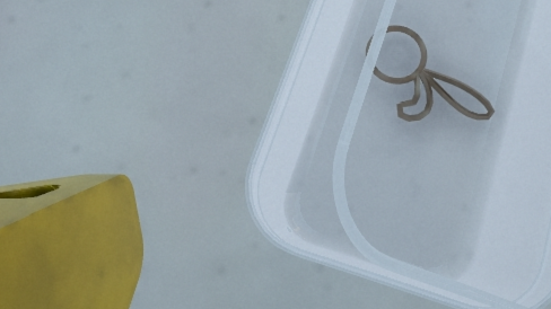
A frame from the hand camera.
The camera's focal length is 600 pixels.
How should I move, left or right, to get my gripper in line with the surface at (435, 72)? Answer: I'd say right.
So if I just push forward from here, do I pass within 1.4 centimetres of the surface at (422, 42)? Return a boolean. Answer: False
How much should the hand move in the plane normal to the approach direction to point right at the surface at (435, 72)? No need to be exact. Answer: The gripper should go 2 centimetres right and 3 centimetres down.
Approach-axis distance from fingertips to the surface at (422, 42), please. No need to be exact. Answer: 12 centimetres ahead.
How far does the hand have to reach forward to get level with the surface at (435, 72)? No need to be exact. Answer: Around 11 centimetres forward.
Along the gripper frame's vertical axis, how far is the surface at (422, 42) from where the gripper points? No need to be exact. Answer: Go 2 centimetres down.
